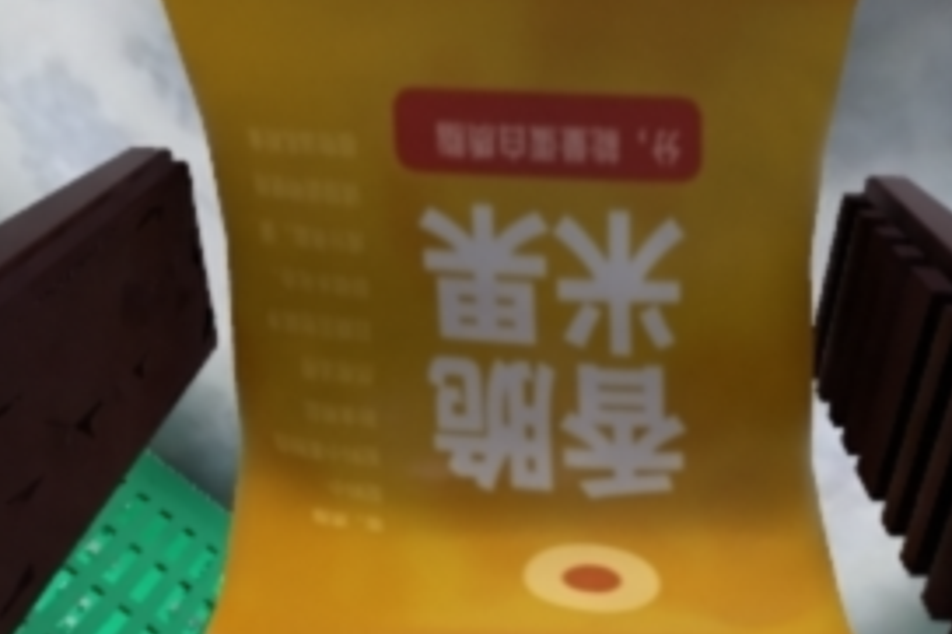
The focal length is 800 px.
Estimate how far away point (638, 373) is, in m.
0.067
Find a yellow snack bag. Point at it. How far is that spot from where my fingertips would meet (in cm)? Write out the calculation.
Where the fingertips would meet: pixel (516, 267), depth ≈ 8.2 cm
Yellow snack bag: pixel (547, 369), depth ≈ 6.7 cm
Ahead = object depth − fingertip depth = 6.7 − 8.2 = -1.5 cm
Right of the fingertips ≈ 0.3 cm
Down from the fingertips ≈ 0.9 cm
Distance = √(ahead² + right² + down²) = √((-1.5)² + 0.3² + 0.9²) = 1.8 cm
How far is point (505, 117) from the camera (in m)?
0.066
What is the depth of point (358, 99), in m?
0.067
